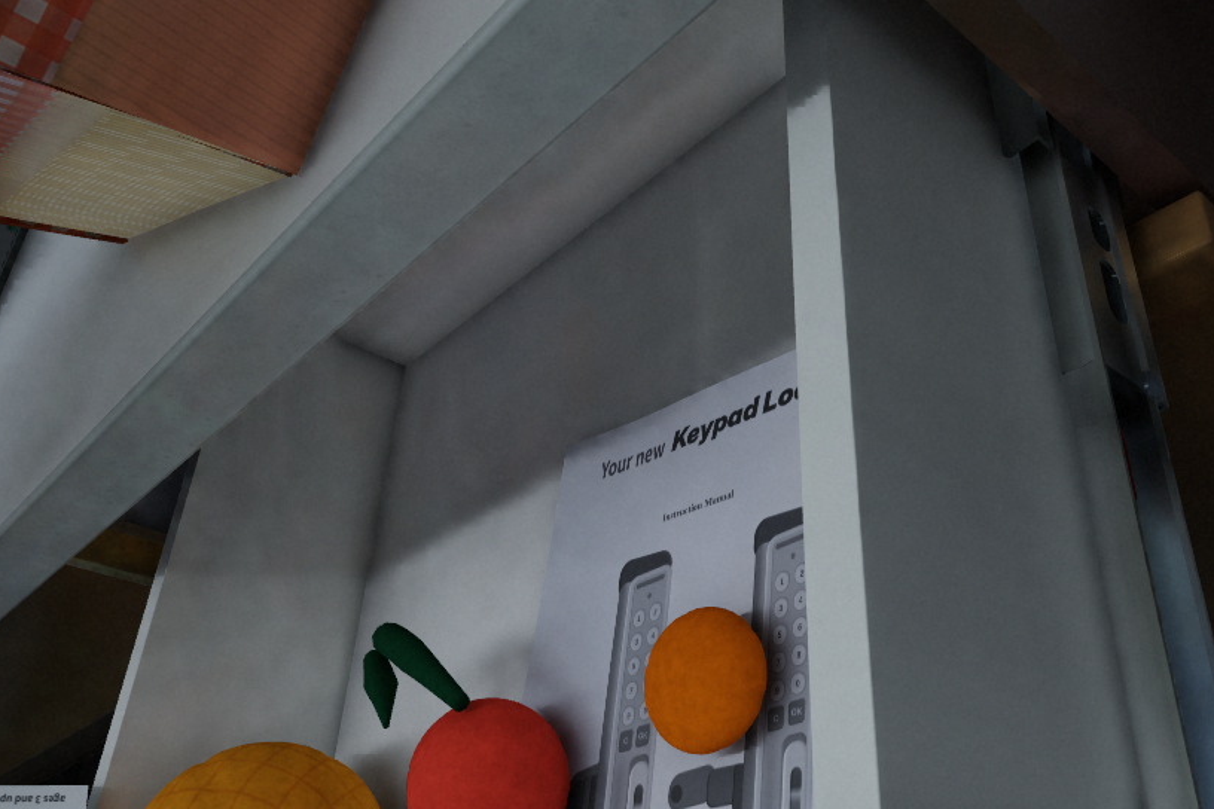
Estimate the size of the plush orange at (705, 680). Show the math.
Physical span ≈ 4.0 cm
Edges: (705, 606), (705, 753)
Span in pixels = 753 − 606 = 147 px
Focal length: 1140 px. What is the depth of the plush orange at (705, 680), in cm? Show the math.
Distance = focal length × physical span ÷ span in pixels = 1140 × 4.0 ÷ 147 = 31.0 cm
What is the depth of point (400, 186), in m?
0.270
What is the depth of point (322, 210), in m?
0.277
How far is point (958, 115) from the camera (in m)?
0.297
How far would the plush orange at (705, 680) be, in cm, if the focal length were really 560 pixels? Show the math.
Distance = focal length × physical span ÷ span in pixels = 560 × 4.0 ÷ 147 = 15.2 cm
